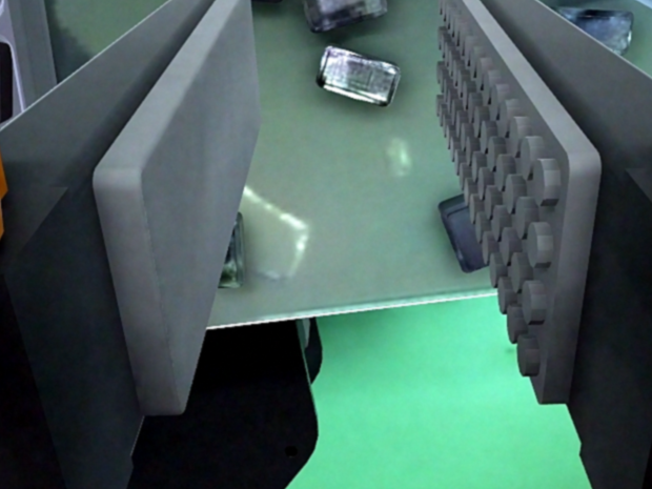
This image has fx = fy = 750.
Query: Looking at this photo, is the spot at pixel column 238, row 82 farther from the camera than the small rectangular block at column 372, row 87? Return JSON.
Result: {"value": false}
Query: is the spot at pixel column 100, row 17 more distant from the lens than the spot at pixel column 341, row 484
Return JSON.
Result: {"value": false}
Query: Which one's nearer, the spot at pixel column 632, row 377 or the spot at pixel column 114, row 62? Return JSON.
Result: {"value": "spot at pixel column 632, row 377"}
